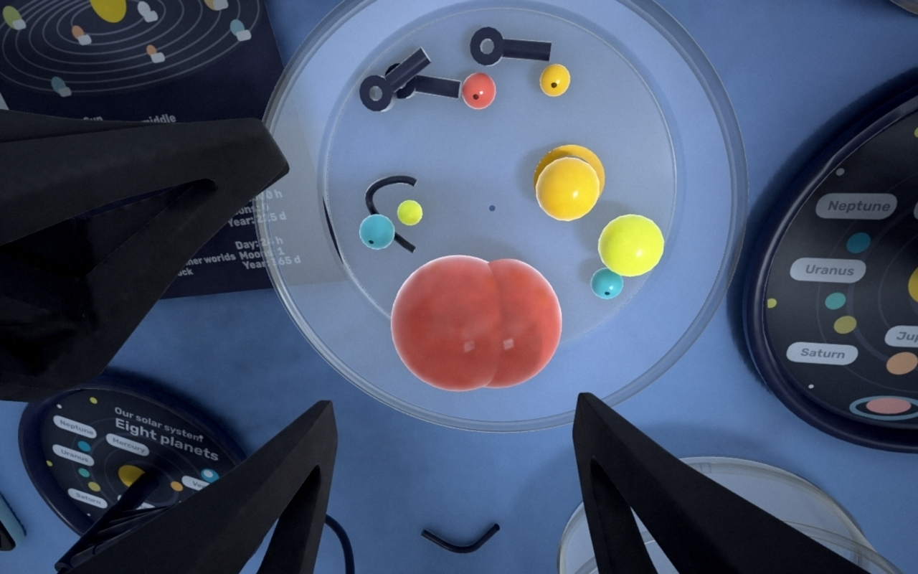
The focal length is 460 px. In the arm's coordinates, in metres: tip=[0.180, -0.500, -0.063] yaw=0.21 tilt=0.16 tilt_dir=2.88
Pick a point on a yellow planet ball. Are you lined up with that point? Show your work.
Yellow planet ball: at (640, 248)
Where the gripper would land: (462, 377)
Gap right in the picture ≈ 0.047 m
Gap up in the picture ≈ 0.032 m
Picture right, in the arm's axes = (cos(yaw), sin(yaw)) = (cos(0.21), sin(0.21)) = (0.978, 0.208)
Picture up, in the arm's axes = (-sin(yaw), cos(yaw)) = (-0.208, 0.978)
Move = gap right × picture right + gap up × picture up = 0.047 × (0.978, 0.208) + 0.032 × (-0.208, 0.978) = (0.039, 0.041) m
Goal = tip + move = (0.180, -0.500) + (0.039, 0.041) = (0.219, -0.459) m
Distance to move = √(0.039² + 0.041²) = 0.057 m
Lined up (within 0.02 m)? 0.057 ≥ 0.02, so no
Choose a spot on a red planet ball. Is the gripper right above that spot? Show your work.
Red planet ball: at (515, 331)
Where the gripper would land: (462, 377)
Gap right in the picture ≈ 0.014 m
Gap up in the picture ≈ 0.012 m
Picture right, in the arm's axes = (cos(yaw), sin(yaw)) = (cos(0.21), sin(0.21)) = (0.978, 0.208)
Picture up, in the arm's axes = (-sin(yaw), cos(yaw)) = (-0.208, 0.978)
Move = gap right × picture right + gap up × picture up = 0.014 × (0.978, 0.208) + 0.012 × (-0.208, 0.978) = (0.011, 0.015) m
Goal = tip + move = (0.180, -0.500) + (0.011, 0.015) = (0.191, -0.485) m
Distance to move = √(0.011² + 0.015²) = 0.019 m
Lined up (within 0.02 m)? 0.019 < 0.02, so yes
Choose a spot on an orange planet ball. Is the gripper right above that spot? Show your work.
Orange planet ball: at (571, 195)
Where the gripper would land: (462, 377)
Gap right in the picture ≈ 0.026 m
Gap up in the picture ≈ 0.047 m
Picture right, in the arm's axes = (cos(yaw), sin(yaw)) = (cos(0.21), sin(0.21)) = (0.978, 0.208)
Picture up, in the arm's axes = (-sin(yaw), cos(yaw)) = (-0.208, 0.978)
Move = gap right × picture right + gap up × picture up = 0.026 × (0.978, 0.208) + 0.047 × (-0.208, 0.978) = (0.016, 0.051) m
Goal = tip + move = (0.180, -0.500) + (0.016, 0.051) = (0.196, -0.449) m
Distance to move = √(0.016² + 0.051²) = 0.053 m
Lined up (within 0.02 m)? 0.053 ≥ 0.02, so no
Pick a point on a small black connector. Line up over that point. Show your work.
Small black connector: at (450, 88)
Where the gripper would land: (462, 377)
Gap right in the picture ≈ -0.008 m
Gap up in the picture ≈ 0.072 m
Picture right, in the arm's axes = (cos(yaw), sin(yaw)) = (cos(0.21), sin(0.21)) = (0.978, 0.208)
Picture up, in the arm's axes = (-sin(yaw), cos(yaw)) = (-0.208, 0.978)
Move = gap right × picture right + gap up × picture up = -0.008 × (0.978, 0.208) + 0.072 × (-0.208, 0.978) = (-0.023, 0.069) m
Goal = tip + move = (0.180, -0.500) + (-0.023, 0.069) = (0.157, -0.431) m
Distance to move = √((-0.023)² + 0.069²) = 0.073 m
Already lined up (within 0.02 m)? 0.073 ≥ 0.02, so no
